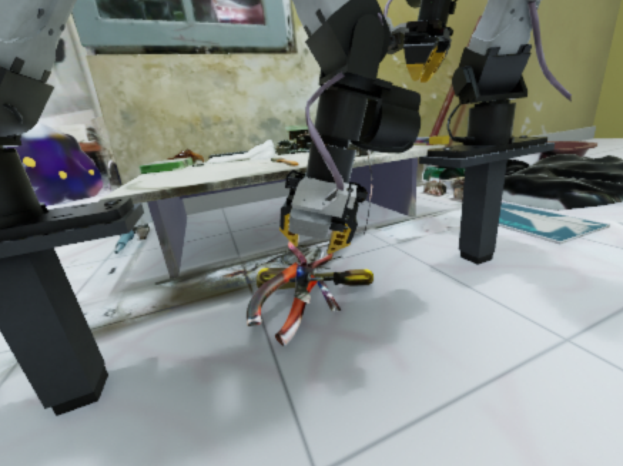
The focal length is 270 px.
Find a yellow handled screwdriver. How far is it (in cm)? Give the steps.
Location: (352, 275)
Endpoints: (322, 277), (373, 277)
Size in the image = 373 - 322 = 51 px
Actual size ≈ 8.5 cm
Distance = focal length * actual size / size in the image = 270 * 8.5 / 51 = 45.0 cm
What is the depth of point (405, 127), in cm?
32.3
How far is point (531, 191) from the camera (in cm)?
73.8
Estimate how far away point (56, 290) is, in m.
0.265
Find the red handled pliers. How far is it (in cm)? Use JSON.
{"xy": [302, 272], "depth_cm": 41.7}
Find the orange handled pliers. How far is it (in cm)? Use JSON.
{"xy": [278, 280], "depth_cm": 41.4}
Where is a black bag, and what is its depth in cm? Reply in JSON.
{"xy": [578, 187], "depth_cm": 68.9}
